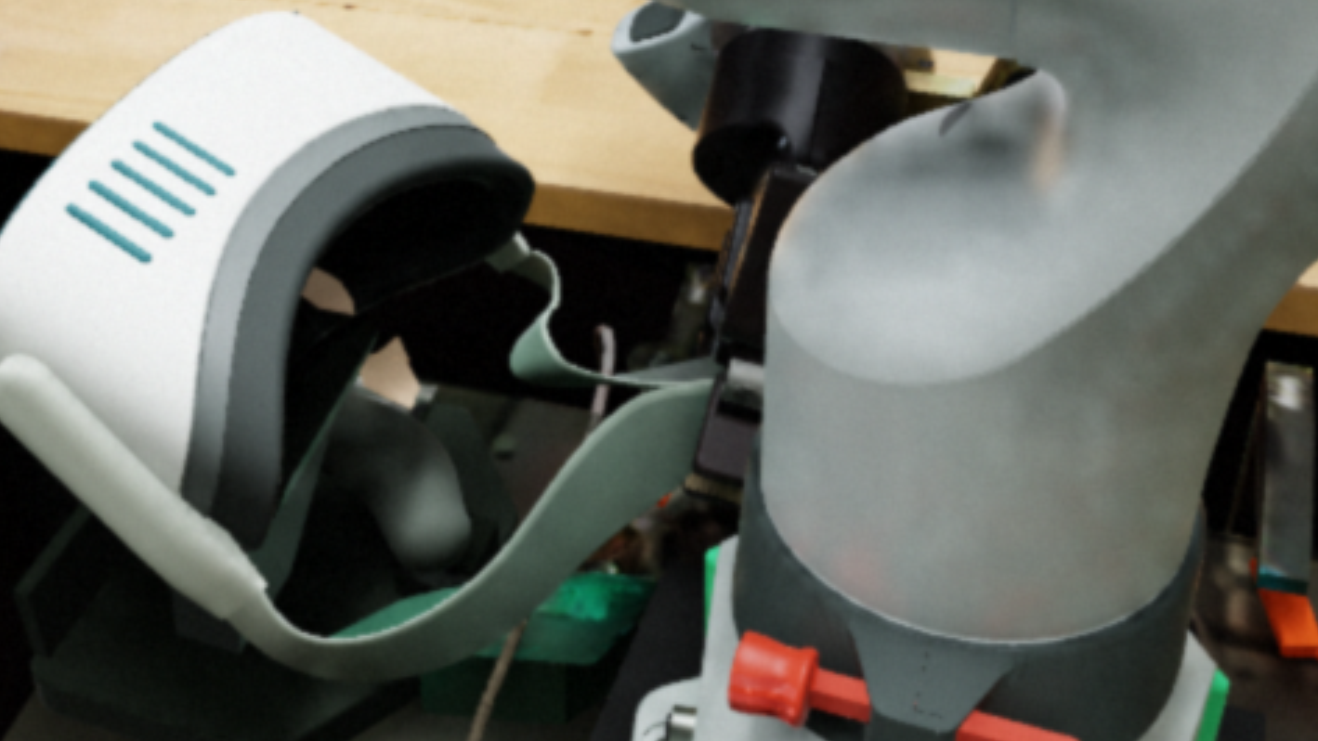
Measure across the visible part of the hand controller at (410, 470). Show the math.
Real span ≈ 3.7 cm
Endpoints: (369, 506), (439, 445)
Span in pixels = √((439 − 369)² + (506 − 445)²) = 93 px
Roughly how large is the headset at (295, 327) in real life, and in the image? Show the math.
Real span ≈ 21.5 cm
Endpoints: (92, 124), (557, 589)
Span in pixels = √((557 − 92)² + (589 − 124)²) = 658 px
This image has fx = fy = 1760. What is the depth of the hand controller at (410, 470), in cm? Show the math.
Distance from the camera = focal length × real span ÷ span in pixels = 1760 × 3.7 ÷ 93 = 70.0 cm
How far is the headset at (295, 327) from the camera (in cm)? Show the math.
Distance from the camera = focal length × real span ÷ span in pixels = 1760 × 21.5 ÷ 658 = 57.5 cm
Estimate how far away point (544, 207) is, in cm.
88.3
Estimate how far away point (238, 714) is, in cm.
65.3
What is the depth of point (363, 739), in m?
0.664
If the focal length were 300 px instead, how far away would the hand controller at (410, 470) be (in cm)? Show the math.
Distance from the camera = focal length × real span ÷ span in pixels = 300 × 3.7 ÷ 93 = 11.9 cm
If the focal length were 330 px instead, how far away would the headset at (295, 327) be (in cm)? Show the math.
Distance from the camera = focal length × real span ÷ span in pixels = 330 × 21.5 ÷ 658 = 10.8 cm
